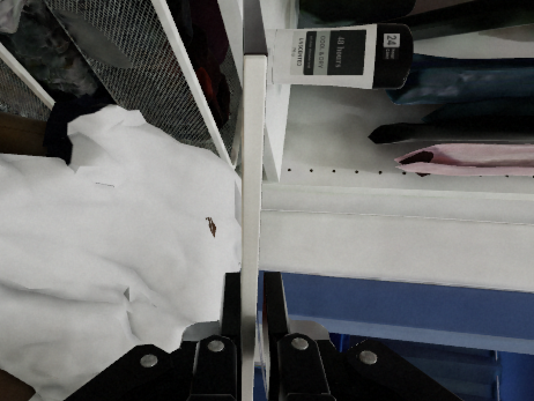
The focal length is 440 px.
Prompt: Teleop check — nudging the hand 6 inches forward, would it still be short of pixel (109, 209)? (yes/no)
Response: yes

Prompt: How far does the camera sit from pixel (30, 187)?
Response: 16.6 inches

Prompt: Give me the fingertip distance to pixel (98, 361).
Response: 13.0 inches

